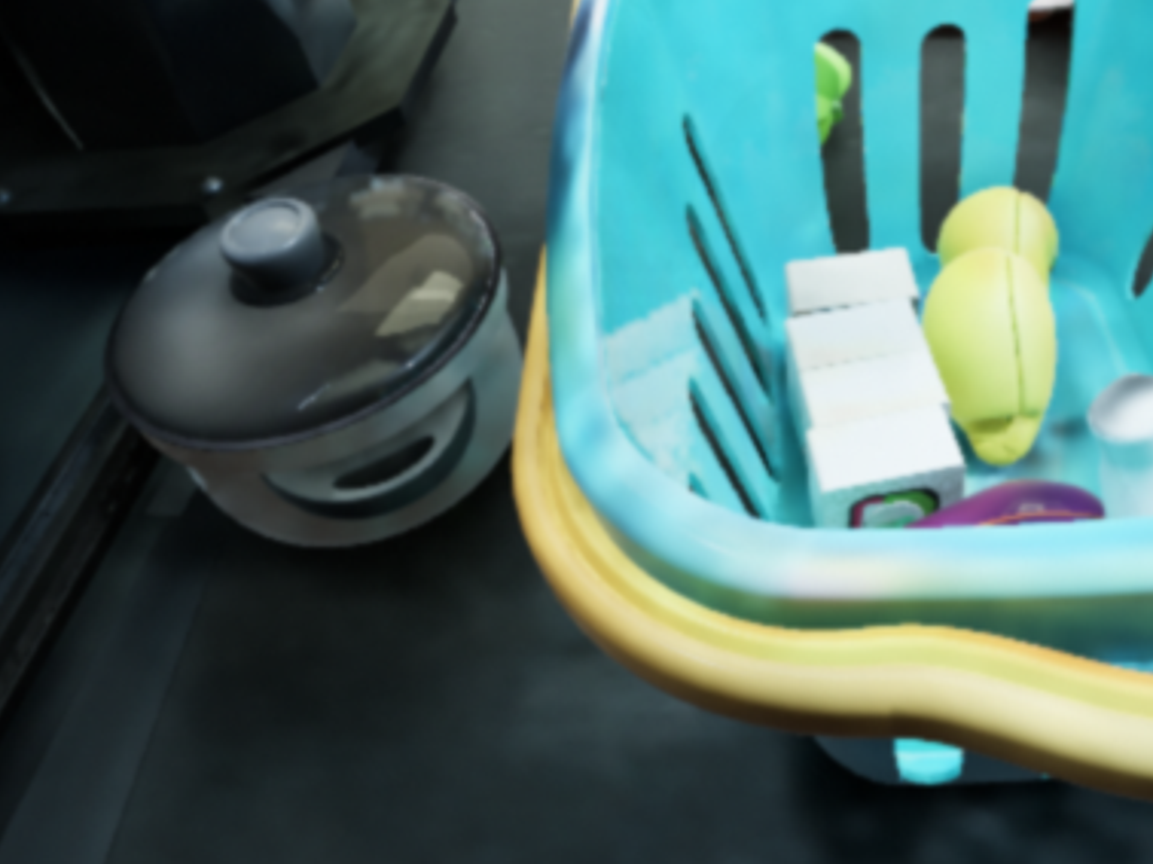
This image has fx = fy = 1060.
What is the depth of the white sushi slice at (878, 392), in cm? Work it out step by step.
Physical size ≈ 3.8 cm
Edges: (799, 408), (939, 381)
Apparent size = √((939 − 799)² + (408 − 381)²) = 143 px
Depth = focal length × physical size ÷ apparent size = 1060 × 3.8 ÷ 143 = 28.2 cm
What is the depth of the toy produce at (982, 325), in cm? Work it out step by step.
Physical size ≈ 3.5 cm
Edges: (921, 324), (1055, 327)
Apparent size = √((1055 − 921)² + (327 − 324)²) = 134 px
Depth = focal length × physical size ÷ apparent size = 1060 × 3.5 ÷ 134 = 27.7 cm
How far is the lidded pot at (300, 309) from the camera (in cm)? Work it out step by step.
Physical size ≈ 11.6 cm
Edges: (103, 379), (499, 247)
Apparent size = √((499 − 103)² + (379 − 247)²) = 417 px
Depth = focal length × physical size ÷ apparent size = 1060 × 11.6 ÷ 417 = 29.5 cm
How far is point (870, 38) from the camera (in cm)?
31.2
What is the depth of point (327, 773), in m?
0.280
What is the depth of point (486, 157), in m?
0.454
